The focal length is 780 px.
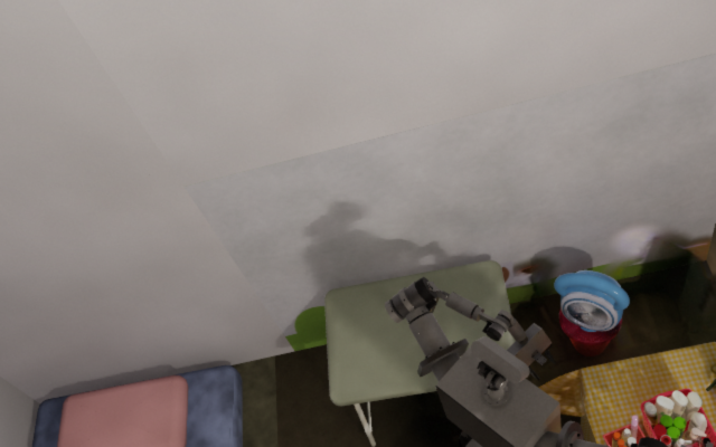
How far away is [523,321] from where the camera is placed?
3.57 meters

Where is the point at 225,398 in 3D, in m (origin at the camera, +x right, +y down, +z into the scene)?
(-0.596, 0.787, 3.514)

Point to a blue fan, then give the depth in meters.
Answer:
(601,311), 3.063 meters

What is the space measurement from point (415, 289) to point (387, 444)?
131.0cm

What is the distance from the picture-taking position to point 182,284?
317.5cm

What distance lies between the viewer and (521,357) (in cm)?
261.4

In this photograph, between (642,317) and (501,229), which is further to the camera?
(642,317)

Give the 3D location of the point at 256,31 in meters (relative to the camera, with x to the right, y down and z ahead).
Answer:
(-0.285, -0.541, 2.205)

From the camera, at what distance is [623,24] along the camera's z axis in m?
2.35

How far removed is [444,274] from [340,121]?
0.94m

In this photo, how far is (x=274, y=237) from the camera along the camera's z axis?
117.91 inches

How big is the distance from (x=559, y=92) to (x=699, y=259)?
4.732 feet

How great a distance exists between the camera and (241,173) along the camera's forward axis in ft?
8.79

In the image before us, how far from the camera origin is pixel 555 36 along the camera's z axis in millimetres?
2354

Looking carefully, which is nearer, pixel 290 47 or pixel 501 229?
pixel 290 47

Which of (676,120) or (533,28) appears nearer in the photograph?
(533,28)

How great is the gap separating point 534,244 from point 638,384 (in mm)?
705

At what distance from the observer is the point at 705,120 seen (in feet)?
9.03
